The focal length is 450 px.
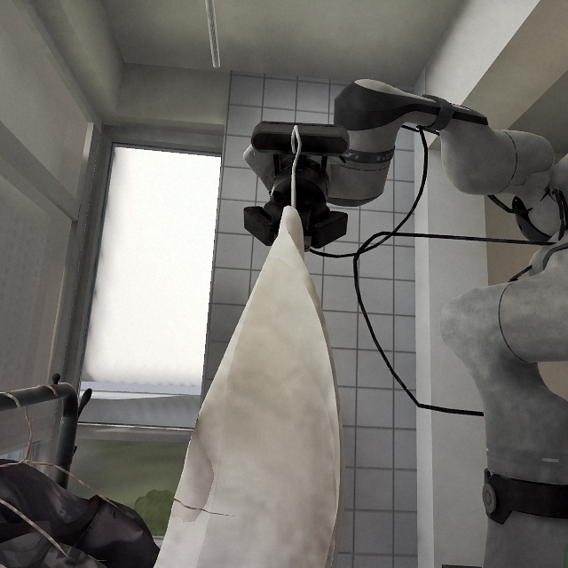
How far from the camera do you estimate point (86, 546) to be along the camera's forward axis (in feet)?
1.98

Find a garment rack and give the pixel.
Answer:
[43, 396]

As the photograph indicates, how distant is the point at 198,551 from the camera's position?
19.9 centimetres

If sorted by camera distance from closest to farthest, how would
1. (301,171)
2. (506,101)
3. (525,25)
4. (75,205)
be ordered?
(301,171), (525,25), (506,101), (75,205)

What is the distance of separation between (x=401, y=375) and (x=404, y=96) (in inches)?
54.29

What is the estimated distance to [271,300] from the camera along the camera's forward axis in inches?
8.53

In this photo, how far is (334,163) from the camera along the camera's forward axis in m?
0.67

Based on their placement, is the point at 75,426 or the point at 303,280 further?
the point at 75,426

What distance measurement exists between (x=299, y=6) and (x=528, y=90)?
87.7 cm

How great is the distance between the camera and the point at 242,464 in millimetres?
207

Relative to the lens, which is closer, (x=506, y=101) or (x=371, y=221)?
(x=506, y=101)

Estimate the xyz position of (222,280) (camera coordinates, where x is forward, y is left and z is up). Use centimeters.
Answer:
(184.4, 25.5, 1.3)

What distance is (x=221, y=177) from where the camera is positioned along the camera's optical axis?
1.94 metres

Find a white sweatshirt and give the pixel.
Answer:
[261, 451]

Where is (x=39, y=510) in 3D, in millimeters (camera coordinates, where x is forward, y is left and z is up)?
(651, 357, -331)

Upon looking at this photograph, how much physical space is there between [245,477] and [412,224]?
1.88 metres

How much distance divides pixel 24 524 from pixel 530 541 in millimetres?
625

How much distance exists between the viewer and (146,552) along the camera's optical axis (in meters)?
0.59

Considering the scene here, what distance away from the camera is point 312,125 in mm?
565
